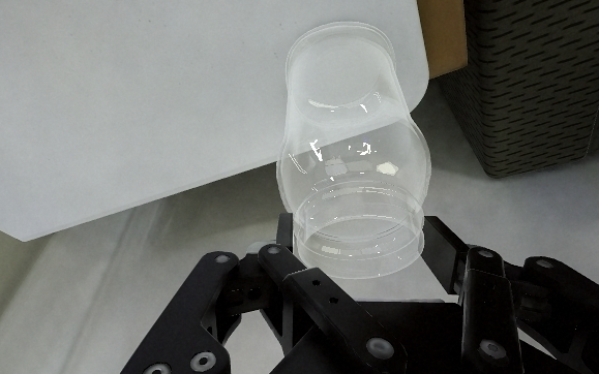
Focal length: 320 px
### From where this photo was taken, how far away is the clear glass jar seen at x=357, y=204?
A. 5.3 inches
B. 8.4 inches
A. 5.3 inches

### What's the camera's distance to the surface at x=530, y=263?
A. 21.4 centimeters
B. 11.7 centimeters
B. 11.7 centimeters

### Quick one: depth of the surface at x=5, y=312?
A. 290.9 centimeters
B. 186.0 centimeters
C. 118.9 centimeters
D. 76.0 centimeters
D. 76.0 centimeters

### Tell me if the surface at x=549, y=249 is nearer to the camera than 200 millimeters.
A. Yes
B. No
B. No

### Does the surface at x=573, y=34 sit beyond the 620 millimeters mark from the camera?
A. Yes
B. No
B. No

